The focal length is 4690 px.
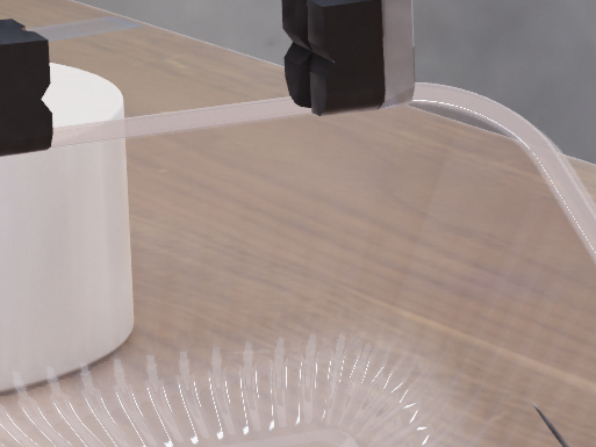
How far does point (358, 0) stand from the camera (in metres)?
0.70

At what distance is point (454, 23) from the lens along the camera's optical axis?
5.344 ft

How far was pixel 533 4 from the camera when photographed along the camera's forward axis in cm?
164.4

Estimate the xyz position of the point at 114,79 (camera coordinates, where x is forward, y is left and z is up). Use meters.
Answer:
(1.233, 0.048, 0.038)

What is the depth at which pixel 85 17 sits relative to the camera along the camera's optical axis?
1.31 metres

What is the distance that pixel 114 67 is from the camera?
49.10 inches

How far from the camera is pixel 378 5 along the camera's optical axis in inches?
27.61

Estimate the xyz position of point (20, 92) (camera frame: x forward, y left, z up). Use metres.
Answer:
(0.684, 0.041, 0.019)

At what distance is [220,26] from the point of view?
158.2 cm

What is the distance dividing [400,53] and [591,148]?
967 millimetres

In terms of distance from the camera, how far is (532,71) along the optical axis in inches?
64.91

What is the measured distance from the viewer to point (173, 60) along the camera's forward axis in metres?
1.25

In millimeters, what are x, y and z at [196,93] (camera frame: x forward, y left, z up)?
(1212, 26, 34)

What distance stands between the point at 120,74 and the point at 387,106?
1.751 ft
